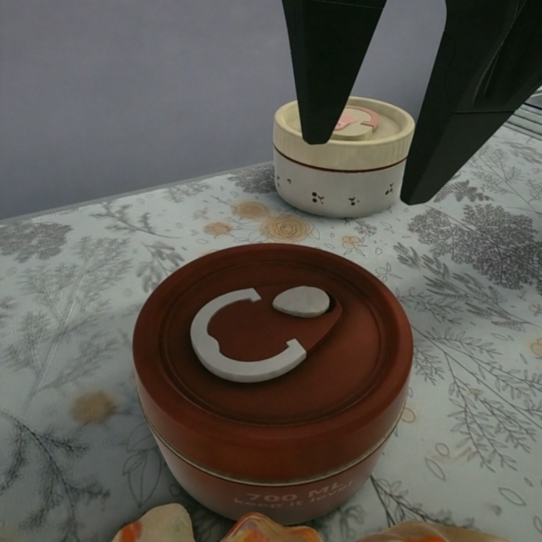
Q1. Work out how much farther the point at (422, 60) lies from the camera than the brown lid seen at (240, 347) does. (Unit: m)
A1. 0.397

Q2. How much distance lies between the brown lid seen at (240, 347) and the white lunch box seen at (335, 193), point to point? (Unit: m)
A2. 0.214

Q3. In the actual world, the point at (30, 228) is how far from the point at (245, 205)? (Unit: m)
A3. 0.174

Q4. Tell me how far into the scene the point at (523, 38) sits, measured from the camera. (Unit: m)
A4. 0.114

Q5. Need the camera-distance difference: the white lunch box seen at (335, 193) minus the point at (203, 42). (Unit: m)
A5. -0.076

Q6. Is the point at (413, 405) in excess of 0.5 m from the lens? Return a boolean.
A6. false

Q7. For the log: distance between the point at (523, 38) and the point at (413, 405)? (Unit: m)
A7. 0.173

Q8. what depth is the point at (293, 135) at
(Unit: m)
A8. 0.347

